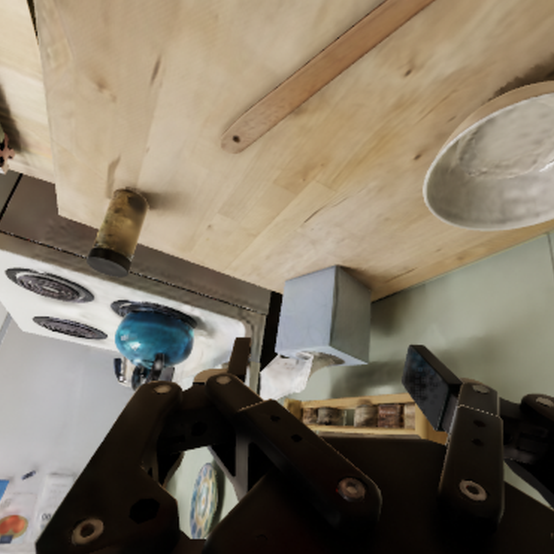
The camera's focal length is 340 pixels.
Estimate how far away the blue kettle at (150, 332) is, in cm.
85.0
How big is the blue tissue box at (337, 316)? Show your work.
Physical size ≈ 15.3 cm
Edges: (280, 311), (370, 319)
Size in the image = sqrt((370 - 280)^2 + (319 - 311)^2) = 90 px
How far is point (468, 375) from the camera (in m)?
0.450
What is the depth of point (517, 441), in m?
0.115
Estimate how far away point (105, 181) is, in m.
0.420
